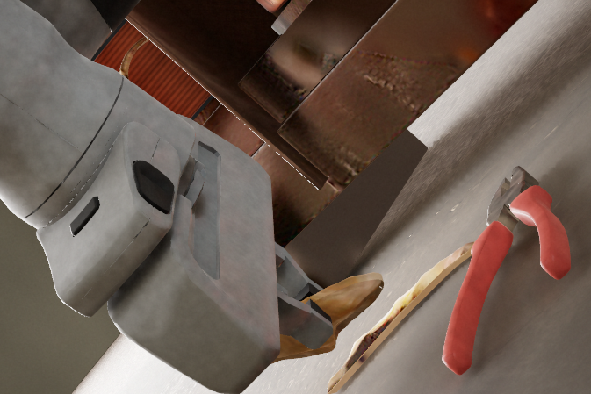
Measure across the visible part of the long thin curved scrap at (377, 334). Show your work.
Actual span ≈ 11.8 cm
Endpoints: (327, 386), (467, 243)
Apparent span = √((467 - 327)² + (386 - 243)²) = 200 px
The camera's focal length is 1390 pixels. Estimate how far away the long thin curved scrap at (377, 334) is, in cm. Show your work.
Distance = focal length · actual span / apparent span = 1390 · 11.8 / 200 = 82.0 cm
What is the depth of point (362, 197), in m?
1.192
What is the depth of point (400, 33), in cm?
93.7
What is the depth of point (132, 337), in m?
0.644
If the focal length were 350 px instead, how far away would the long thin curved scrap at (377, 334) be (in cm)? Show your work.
Distance = focal length · actual span / apparent span = 350 · 11.8 / 200 = 20.6 cm
